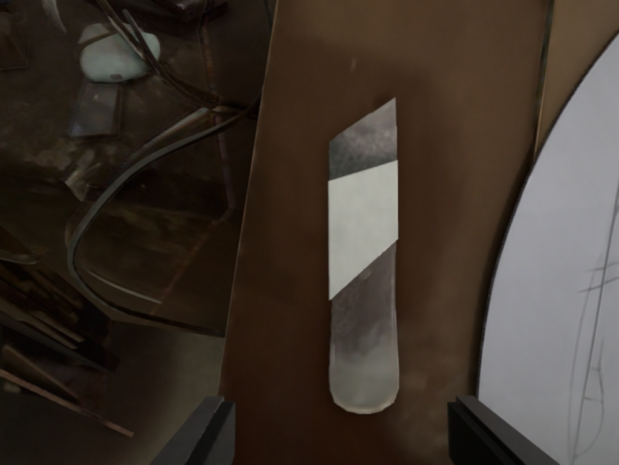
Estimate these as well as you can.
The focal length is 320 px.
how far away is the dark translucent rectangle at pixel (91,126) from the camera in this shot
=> 0.192 m, roughly.
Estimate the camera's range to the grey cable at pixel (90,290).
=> The grey cable at pixel (90,290) sits about 0.216 m away.
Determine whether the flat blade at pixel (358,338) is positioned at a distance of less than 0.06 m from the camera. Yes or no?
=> No.
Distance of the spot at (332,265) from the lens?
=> I'd estimate 0.144 m.
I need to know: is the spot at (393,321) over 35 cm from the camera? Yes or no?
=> No.
